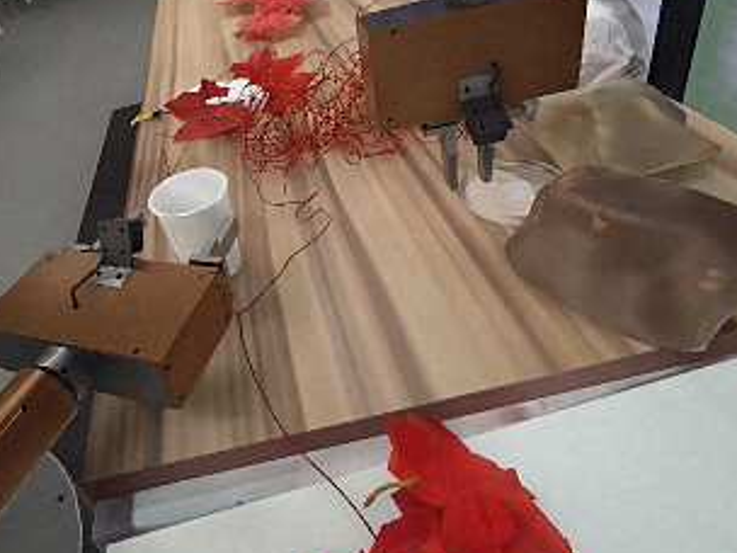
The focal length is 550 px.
lens-to-dark brown crumpled sheet located at (696, 277) distance: 15.4 inches
farther from camera (the point at (42, 527) vs the point at (449, 488)): the point at (42, 527)
3D distance between the point at (241, 301) and the dark brown crumpled sheet located at (696, 277): 12.4 inches
the point at (454, 253) range from camera: 19.3 inches
front-most of the point at (663, 190), the point at (8, 474): the point at (8, 474)
estimated depth of the point at (408, 20): 15.1 inches
the point at (241, 301) depth: 18.4 inches
